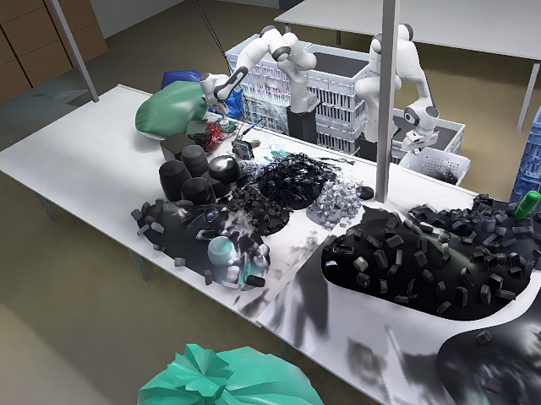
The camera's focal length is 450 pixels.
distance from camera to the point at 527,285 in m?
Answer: Roughly 1.83 m.
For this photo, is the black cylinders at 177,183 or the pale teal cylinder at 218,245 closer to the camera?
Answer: I'd say the pale teal cylinder.
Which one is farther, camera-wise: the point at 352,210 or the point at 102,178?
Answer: It's the point at 102,178.
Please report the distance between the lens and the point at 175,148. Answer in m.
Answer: Roughly 2.69 m from the viewpoint.
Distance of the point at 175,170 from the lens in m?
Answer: That's 2.41 m.
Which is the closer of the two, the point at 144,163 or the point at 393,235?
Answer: That would be the point at 393,235.
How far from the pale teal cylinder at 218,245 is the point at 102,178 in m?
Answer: Around 1.12 m.
